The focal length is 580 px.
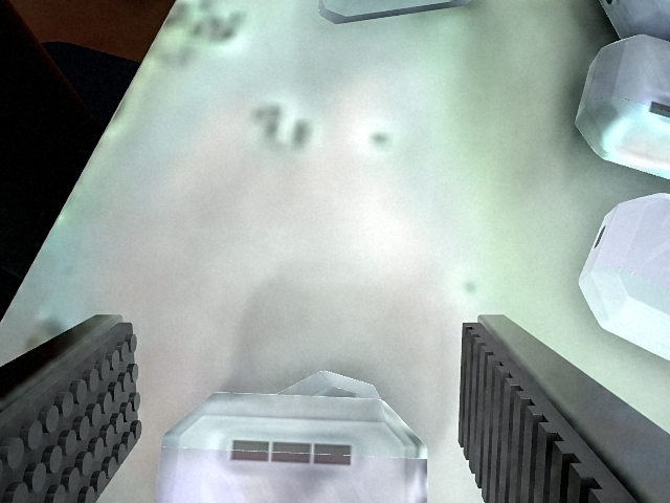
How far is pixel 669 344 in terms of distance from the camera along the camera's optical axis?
0.502 ft

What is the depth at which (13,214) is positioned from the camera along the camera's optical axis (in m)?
0.418

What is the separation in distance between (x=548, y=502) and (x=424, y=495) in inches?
2.65

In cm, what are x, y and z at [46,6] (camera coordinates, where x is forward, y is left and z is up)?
(114.3, 57.0, 48.3)

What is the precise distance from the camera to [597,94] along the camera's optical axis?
177 millimetres

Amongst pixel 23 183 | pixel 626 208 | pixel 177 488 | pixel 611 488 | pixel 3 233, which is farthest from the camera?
pixel 3 233

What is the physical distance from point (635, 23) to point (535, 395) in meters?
0.169

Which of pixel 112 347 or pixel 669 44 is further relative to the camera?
pixel 669 44

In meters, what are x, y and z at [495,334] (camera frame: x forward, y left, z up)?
(0.089, -0.025, -0.013)

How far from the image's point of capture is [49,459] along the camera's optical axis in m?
0.068

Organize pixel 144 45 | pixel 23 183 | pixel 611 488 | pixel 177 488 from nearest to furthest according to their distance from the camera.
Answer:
pixel 611 488 < pixel 177 488 < pixel 23 183 < pixel 144 45

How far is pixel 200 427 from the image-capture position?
12.3 centimetres

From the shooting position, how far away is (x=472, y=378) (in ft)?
0.298

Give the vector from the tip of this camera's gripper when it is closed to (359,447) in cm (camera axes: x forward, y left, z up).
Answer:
(1.8, -1.1, -1.9)

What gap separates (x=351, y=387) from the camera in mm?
147

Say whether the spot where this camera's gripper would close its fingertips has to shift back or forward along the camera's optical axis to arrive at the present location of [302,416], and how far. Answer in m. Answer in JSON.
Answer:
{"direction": "forward", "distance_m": 0.021}

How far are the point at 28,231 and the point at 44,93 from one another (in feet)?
0.373

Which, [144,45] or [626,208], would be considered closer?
[626,208]

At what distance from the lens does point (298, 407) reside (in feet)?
0.417

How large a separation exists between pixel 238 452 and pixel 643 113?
0.484 ft

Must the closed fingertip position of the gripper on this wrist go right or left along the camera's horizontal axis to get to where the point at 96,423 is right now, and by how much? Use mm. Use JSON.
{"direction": "left", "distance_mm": 28}

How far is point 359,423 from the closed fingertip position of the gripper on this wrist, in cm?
2.7

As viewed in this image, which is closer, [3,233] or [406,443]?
[406,443]

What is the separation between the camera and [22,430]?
6.4 cm

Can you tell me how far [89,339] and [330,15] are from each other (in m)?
0.155

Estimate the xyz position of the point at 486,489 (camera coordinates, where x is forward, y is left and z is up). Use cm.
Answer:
(8.3, -2.2, -3.4)
